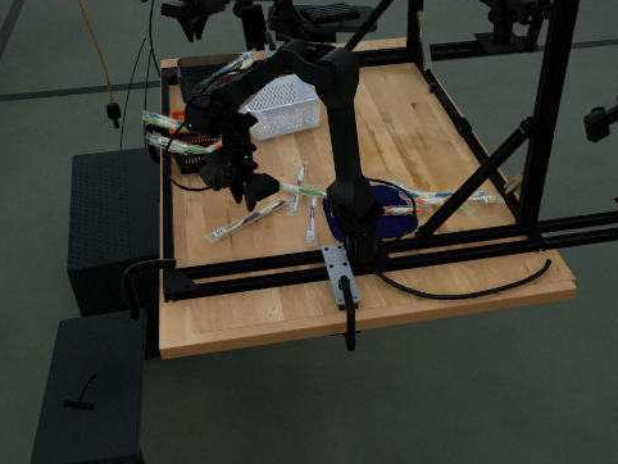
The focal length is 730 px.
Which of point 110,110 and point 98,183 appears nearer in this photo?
point 110,110

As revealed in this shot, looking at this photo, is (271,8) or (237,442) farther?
(271,8)

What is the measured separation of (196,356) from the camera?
7.510 ft

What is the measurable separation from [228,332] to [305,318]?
0.460 ft

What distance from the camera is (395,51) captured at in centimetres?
221.3

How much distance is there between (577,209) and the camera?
9.287 ft

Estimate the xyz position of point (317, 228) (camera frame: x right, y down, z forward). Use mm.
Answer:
(18, -7, 1543)

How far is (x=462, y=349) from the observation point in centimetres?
226.3

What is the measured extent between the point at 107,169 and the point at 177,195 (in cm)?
85.6

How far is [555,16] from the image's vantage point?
1.21 m

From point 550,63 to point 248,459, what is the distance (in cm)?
129.3

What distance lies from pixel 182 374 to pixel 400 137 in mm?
992

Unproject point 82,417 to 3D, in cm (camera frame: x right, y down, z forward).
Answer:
(-49.7, 40.8, 162.3)

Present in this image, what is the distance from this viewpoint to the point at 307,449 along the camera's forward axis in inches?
78.42

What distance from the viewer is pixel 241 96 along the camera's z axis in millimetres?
1348

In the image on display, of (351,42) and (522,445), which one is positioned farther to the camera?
(351,42)

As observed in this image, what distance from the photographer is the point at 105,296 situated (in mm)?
2103

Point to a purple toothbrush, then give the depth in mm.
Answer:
(254, 217), 1565 mm
